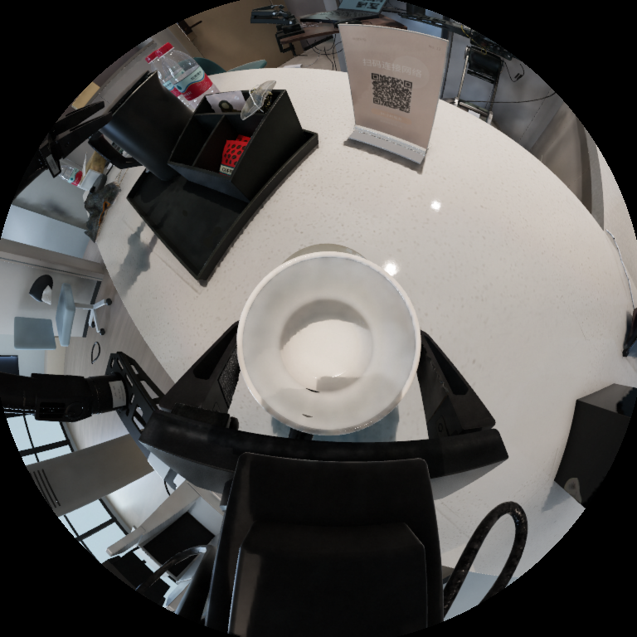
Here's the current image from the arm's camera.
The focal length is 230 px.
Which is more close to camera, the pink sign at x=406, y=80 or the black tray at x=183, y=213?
the pink sign
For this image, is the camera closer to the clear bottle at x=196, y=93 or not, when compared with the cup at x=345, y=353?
no
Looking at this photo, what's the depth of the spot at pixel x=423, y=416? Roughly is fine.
8 inches
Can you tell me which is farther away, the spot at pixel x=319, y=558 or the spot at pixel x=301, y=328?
the spot at pixel x=301, y=328
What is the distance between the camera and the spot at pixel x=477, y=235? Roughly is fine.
7 inches
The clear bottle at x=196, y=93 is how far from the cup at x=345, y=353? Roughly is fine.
21 inches
